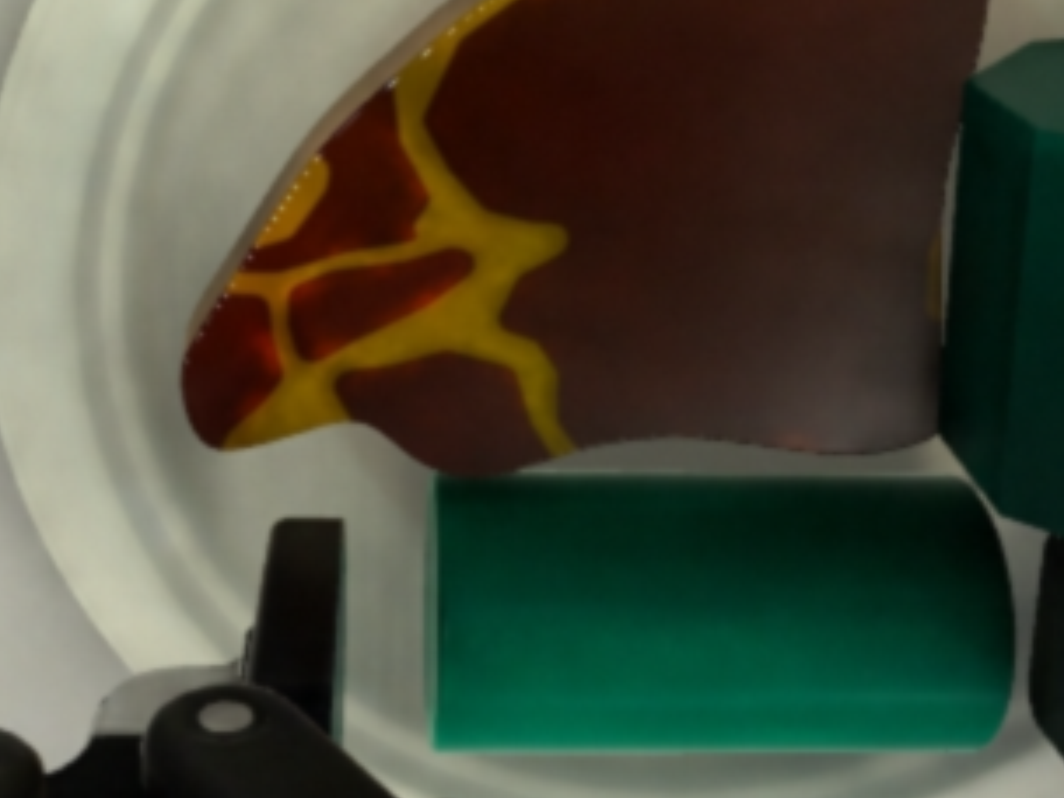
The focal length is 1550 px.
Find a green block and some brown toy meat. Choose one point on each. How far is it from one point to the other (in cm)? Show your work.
Green block: pixel (764, 558), depth ≈ 16.1 cm
Brown toy meat: pixel (642, 278), depth ≈ 15.9 cm
Difference across the image ≈ 3.2 cm
Depth difference = 16.1 − 15.9 = 0.2 cm
Distance = √(difference across the image² + depth difference²) = √(3.2² + 0.2²) = 3.2 cm
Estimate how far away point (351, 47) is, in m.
0.16
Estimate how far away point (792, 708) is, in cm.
16.0
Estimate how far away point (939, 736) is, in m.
0.16
